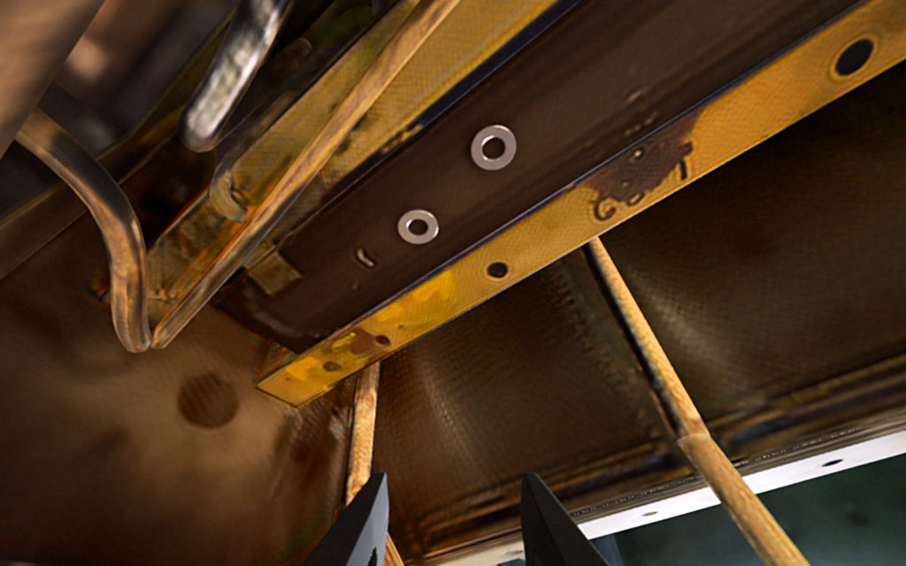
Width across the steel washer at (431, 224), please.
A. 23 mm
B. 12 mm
A
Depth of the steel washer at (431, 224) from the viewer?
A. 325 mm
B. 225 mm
B
